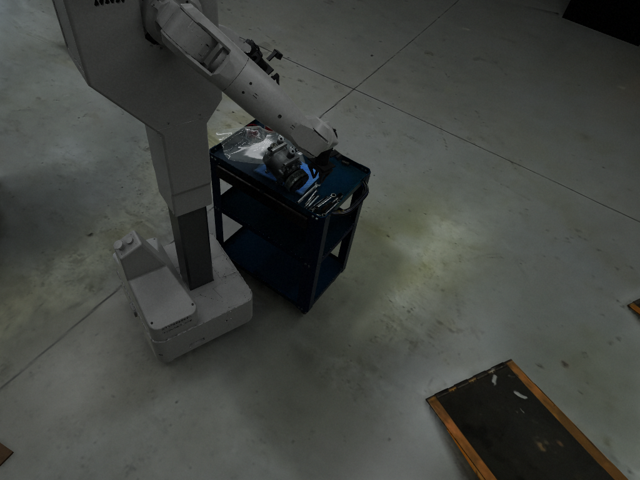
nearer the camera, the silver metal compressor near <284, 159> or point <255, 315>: the silver metal compressor near <284, 159>
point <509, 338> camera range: 2.54 metres
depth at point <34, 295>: 2.35 metres
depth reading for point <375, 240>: 2.88 metres
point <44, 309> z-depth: 2.31 metres
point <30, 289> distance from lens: 2.37 metres
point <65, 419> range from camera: 2.00 metres
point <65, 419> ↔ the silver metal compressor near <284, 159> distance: 1.46 metres
